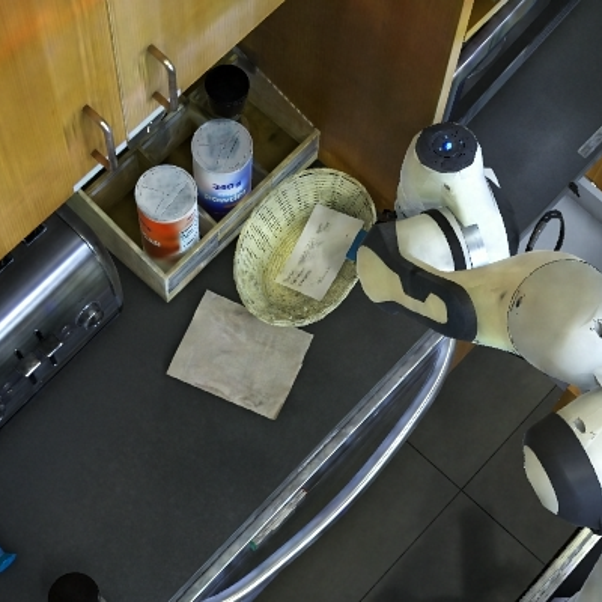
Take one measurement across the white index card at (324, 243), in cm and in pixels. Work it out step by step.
True span: about 12.7 cm
Edge pixels: (298, 291), (341, 212)
Span in the image = sqrt((341 - 298)^2 + (291 - 212)^2) = 90 px
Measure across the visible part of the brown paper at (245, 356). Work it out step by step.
True span: about 15.5 cm
Edge pixels: (186, 331), (294, 378)
Span in the image = sqrt((294 - 186)^2 + (378 - 331)^2) = 118 px
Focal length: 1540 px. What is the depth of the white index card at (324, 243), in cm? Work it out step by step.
Distance from the camera = focal length * true span / span in the image = 1540 * 12.7 / 90 = 217.3 cm
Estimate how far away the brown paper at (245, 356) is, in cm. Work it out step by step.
Distance from the camera = focal length * true span / span in the image = 1540 * 15.5 / 118 = 202.3 cm
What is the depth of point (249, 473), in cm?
198.4
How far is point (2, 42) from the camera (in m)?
1.253
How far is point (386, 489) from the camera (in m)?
2.868
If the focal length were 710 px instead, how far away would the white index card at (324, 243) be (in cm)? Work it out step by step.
Distance from the camera = focal length * true span / span in the image = 710 * 12.7 / 90 = 100.2 cm
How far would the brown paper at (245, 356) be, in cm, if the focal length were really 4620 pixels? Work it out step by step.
Distance from the camera = focal length * true span / span in the image = 4620 * 15.5 / 118 = 606.9 cm
